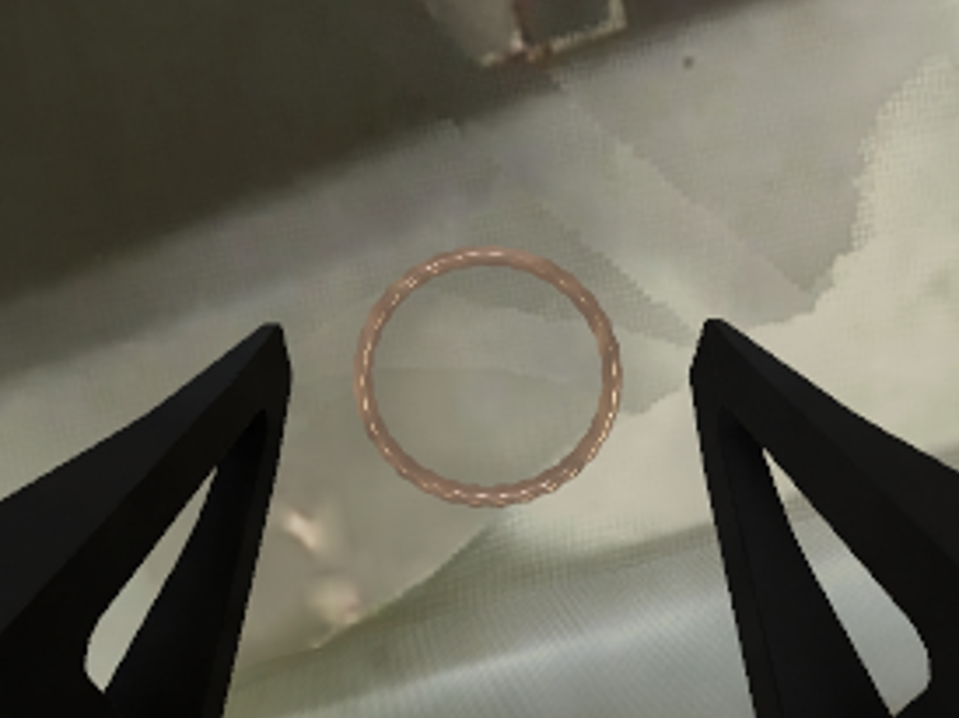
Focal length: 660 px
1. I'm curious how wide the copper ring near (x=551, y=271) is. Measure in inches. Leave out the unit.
2.2
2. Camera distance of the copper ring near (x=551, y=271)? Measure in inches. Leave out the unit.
5.2
